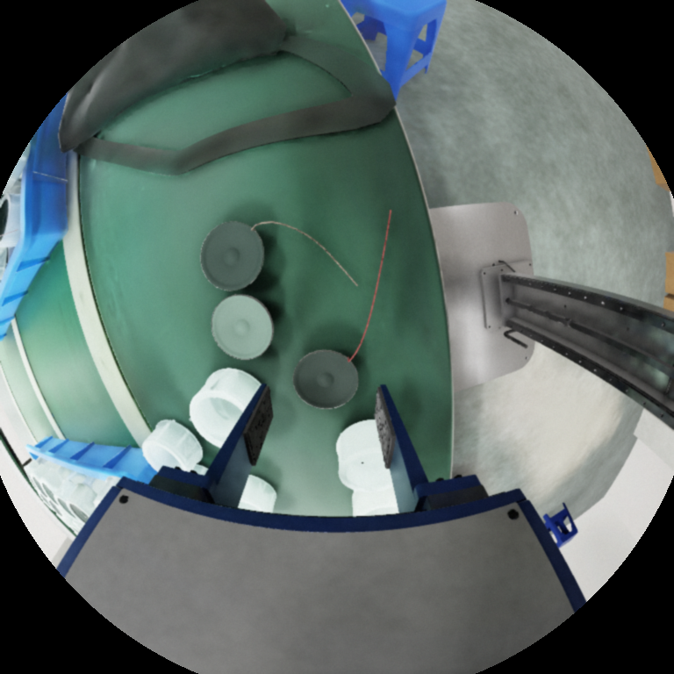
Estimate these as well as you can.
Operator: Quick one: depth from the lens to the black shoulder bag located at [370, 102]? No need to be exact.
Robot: 14 cm
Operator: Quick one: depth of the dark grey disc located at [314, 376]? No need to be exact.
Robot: 20 cm
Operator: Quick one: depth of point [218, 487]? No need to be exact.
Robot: 8 cm
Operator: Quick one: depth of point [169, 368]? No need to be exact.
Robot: 21 cm
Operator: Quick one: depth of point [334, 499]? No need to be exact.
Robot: 27 cm
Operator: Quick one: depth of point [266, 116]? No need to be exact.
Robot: 15 cm
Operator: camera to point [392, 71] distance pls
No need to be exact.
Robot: 50 cm
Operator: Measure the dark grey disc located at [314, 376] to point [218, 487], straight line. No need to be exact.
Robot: 12 cm
